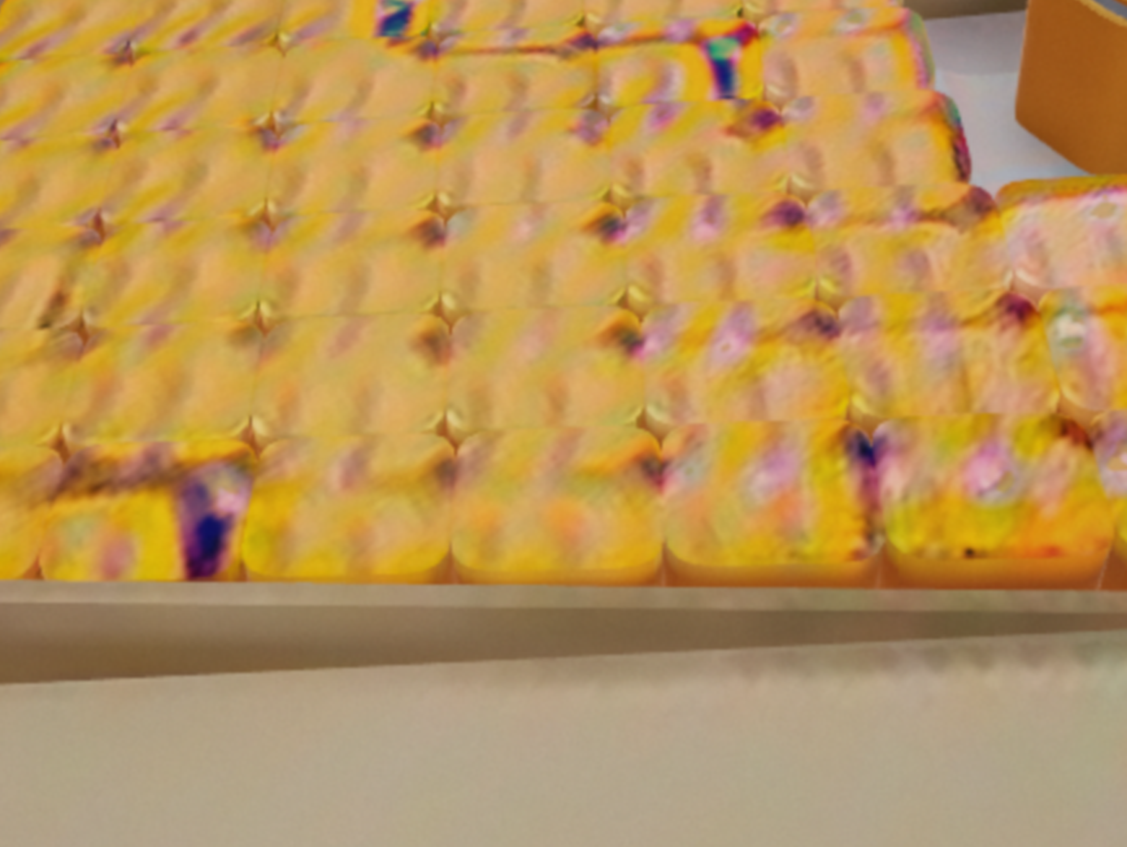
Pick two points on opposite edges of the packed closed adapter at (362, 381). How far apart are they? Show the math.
Actual size ≈ 3.1 cm
Edges: (257, 387), (446, 378)
Size in pixels = √((446 - 257)² + (387 - 378)²) = 189 px
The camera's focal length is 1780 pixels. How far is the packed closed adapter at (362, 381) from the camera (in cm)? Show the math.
Depth = focal length × actual size / size in pixels = 1780 × 3.1 / 189 = 29.2 cm
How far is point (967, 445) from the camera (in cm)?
26.0
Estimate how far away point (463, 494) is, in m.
0.265
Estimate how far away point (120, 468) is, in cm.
27.6
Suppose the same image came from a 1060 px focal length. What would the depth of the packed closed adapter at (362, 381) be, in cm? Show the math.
Depth = focal length × actual size / size in pixels = 1060 × 3.1 / 189 = 17.4 cm
